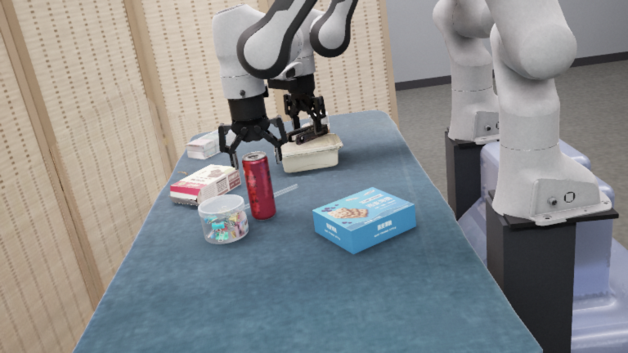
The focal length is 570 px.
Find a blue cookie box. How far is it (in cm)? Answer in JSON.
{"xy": [361, 221], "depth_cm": 109.9}
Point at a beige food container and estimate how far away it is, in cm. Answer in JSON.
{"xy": [313, 161], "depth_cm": 153.2}
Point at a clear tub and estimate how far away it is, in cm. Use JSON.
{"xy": [226, 229], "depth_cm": 118.1}
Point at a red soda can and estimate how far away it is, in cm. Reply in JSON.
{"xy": [252, 171], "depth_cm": 123.3}
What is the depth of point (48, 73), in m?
1.776
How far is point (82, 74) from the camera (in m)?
1.891
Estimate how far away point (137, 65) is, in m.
2.105
